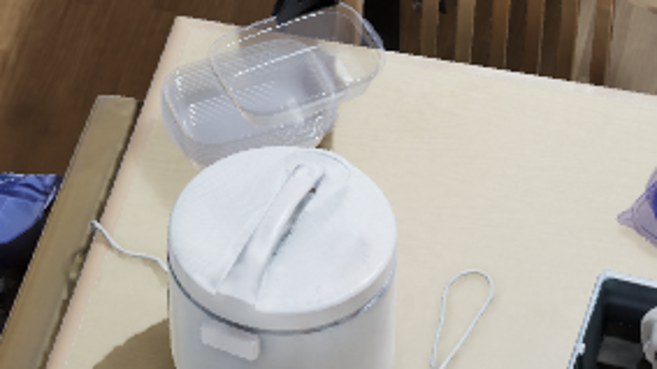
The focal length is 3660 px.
<question>Is the clear plastic container @ (314, 80) less than 3 meters from the camera? Return a boolean.</question>
<answer>false</answer>
<question>Is the white rice cooker @ (312, 319) less than 10 meters from the camera? Return a boolean.</question>
<answer>true</answer>
<question>Is the spot at (639, 45) less than 14 meters from the camera? Return a boolean.</question>
<answer>true</answer>
<question>Is the spot at (80, 45) less than 9 meters from the camera? Return a boolean.</question>
<answer>true</answer>
<question>Is the spot at (73, 321) less than 3 meters from the camera? Return a boolean.</question>
<answer>false</answer>
